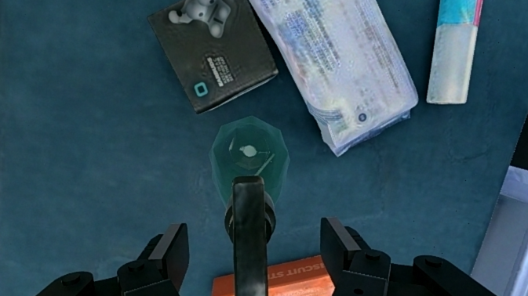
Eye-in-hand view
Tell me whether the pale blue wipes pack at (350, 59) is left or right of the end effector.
right
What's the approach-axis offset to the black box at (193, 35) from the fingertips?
20.7 centimeters
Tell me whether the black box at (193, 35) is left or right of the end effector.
left
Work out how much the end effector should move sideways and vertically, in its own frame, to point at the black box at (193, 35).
5.8 centimeters to the left, 12.9 centimeters up
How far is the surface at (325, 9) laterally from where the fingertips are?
7.8 centimeters to the right
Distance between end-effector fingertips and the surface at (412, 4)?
39.7 centimeters
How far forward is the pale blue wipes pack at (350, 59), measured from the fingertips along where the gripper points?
20.3 centimeters
